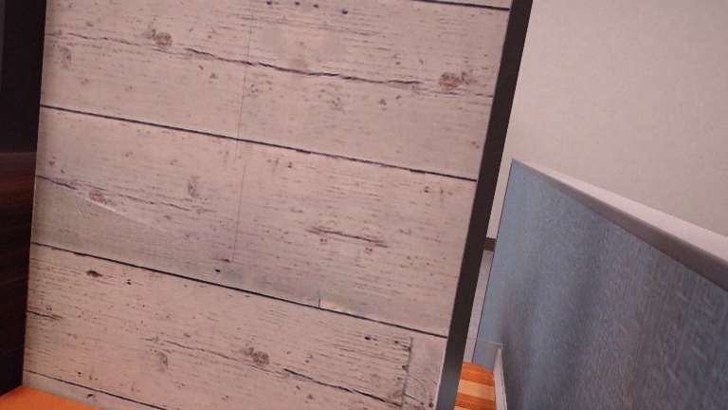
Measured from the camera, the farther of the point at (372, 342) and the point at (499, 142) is the point at (372, 342).
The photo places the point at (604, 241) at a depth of 0.487 meters.
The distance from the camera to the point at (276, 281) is 0.377 meters.
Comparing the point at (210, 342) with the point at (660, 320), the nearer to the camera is the point at (660, 320).
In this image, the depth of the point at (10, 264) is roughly 0.399 meters.
